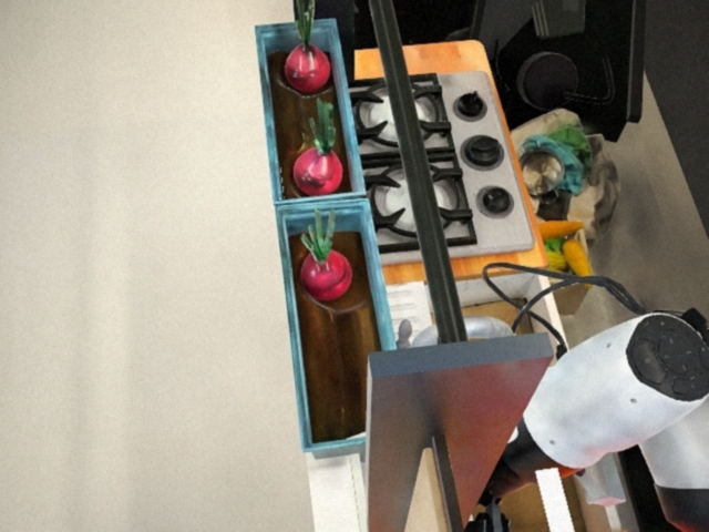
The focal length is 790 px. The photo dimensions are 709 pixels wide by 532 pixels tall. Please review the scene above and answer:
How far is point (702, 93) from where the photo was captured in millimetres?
1862

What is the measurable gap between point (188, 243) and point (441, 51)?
0.736 m

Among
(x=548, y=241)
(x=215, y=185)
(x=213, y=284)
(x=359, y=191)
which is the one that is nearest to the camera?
(x=359, y=191)

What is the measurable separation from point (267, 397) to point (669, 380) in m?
1.031

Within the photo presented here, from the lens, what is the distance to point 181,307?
158.7cm

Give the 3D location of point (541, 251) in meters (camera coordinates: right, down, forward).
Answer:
(0.237, -0.019, 1.002)

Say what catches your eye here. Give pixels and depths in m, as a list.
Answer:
- stove knob (479,150): 1.038 m
- red radish (330,282): 0.797 m

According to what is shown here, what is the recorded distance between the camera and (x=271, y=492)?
1.413 metres

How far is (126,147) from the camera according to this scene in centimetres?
177.7

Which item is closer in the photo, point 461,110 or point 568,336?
point 461,110

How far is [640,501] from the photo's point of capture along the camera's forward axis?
137.5 cm

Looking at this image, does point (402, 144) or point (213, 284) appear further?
point (213, 284)

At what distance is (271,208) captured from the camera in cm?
170.2

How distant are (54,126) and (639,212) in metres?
1.320

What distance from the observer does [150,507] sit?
1399 millimetres

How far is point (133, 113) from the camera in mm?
1824

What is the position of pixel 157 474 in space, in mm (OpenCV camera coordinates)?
(-355, 378, 1427)

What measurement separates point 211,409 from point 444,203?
0.703 m
